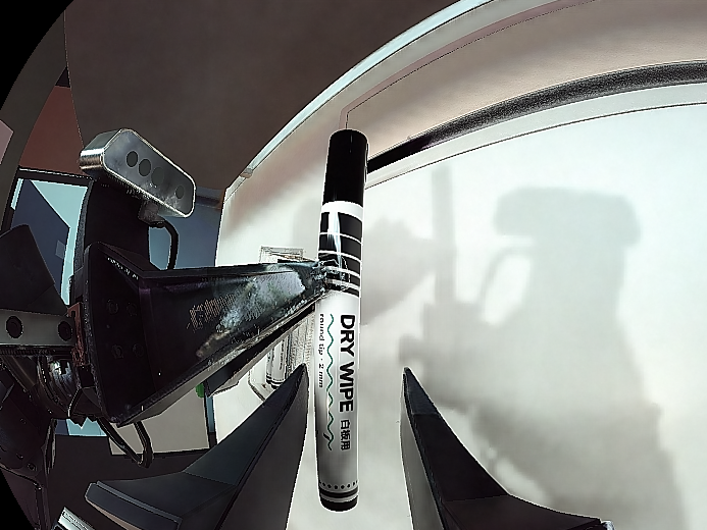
relative position of the spot at pixel x=223, y=97 wrt fingertips in gripper coords
Reply in plain English. Answer: Should be 18.0 cm to the left, 16.0 cm up and 26.9 cm forward.
Fingertips: closer than 9 cm to the spot at pixel x=508, y=81? (yes/no) Answer: no
Looking at this frame, how far are the fingertips from the spot at pixel x=572, y=39? Reply in plain English. Answer: 23.3 cm from the fingertips.
